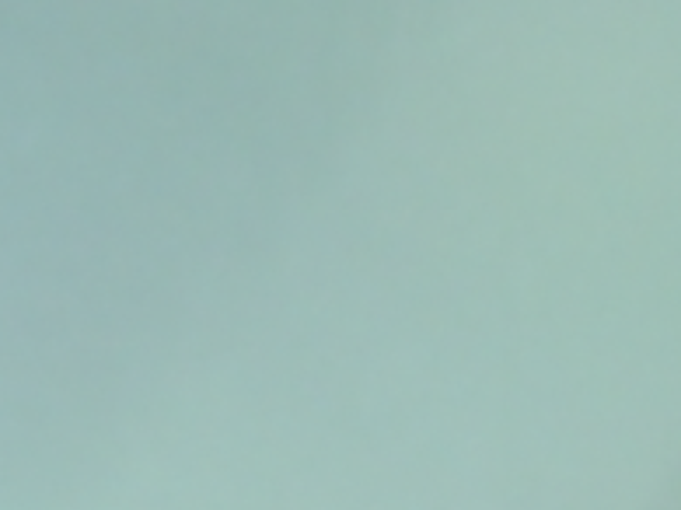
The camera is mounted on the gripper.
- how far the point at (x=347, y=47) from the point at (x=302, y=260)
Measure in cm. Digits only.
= 2.8
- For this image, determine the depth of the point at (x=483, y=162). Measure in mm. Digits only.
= 202
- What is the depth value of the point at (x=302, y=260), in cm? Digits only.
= 20.5
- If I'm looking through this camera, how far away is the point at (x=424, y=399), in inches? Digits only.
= 8.3
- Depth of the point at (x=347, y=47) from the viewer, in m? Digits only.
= 0.197
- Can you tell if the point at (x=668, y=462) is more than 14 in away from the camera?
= No.
